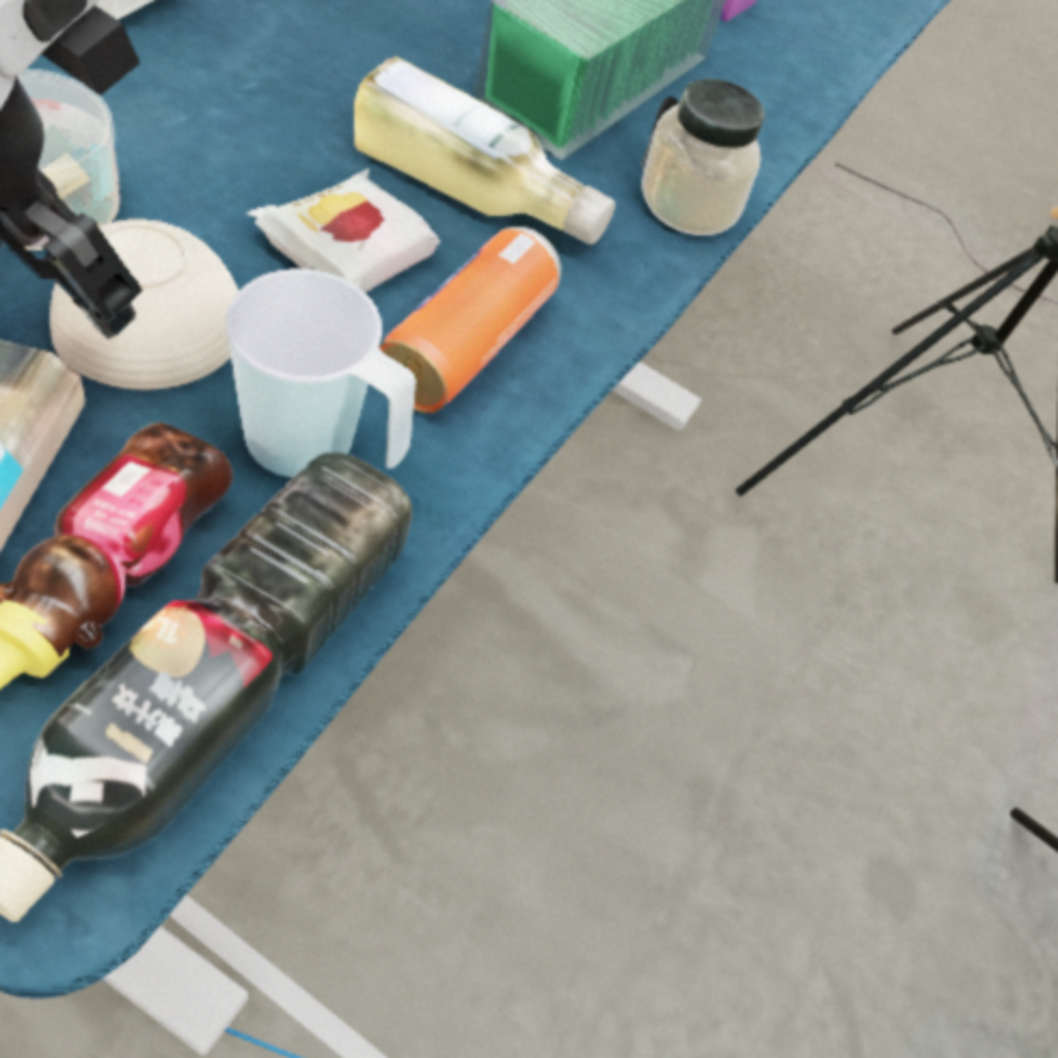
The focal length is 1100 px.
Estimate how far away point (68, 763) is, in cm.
47.1
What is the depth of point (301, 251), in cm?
73.8
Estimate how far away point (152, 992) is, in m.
1.17
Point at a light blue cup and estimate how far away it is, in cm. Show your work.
Position in the image: (314, 370)
Edge pixels: (235, 385), (392, 359)
Apparent span = √((392 − 235)² + (385 − 359)²) = 159 px
Physical span ≈ 8.8 cm
Depth = focal length × physical span ÷ apparent span = 1100 × 8.8 ÷ 159 = 60.9 cm
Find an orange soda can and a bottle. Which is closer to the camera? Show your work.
Orange soda can: pixel (510, 281), depth ≈ 72.4 cm
Bottle: pixel (460, 137), depth ≈ 79.8 cm
Comparison: 72.4 < 79.8
Closer to the camera: orange soda can
